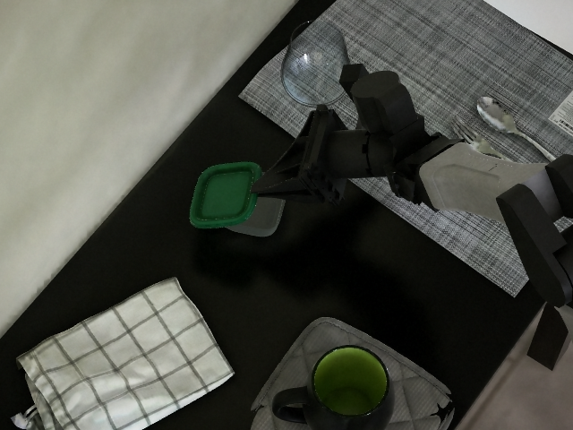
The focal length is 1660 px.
How far is the silver spoon at pixel (487, 104) away from the glass at pixel (318, 40) in meters?
Answer:
0.23
Range to the silver fork at pixel (484, 148) in meters?
Answer:
2.12
Depth of the glass at pixel (318, 40) from the viewer in meters?
Answer:
2.14
please estimate depth for the white checked towel at pixel (121, 349)
In meters, please.
Answer:
1.97
What's the distance from my viewpoint to the round container at pixel (347, 375) in meters?
Answer:
1.94
What's the 3D distance the white checked towel at pixel (121, 349) to pixel (471, 391) in meters?
Answer:
0.42
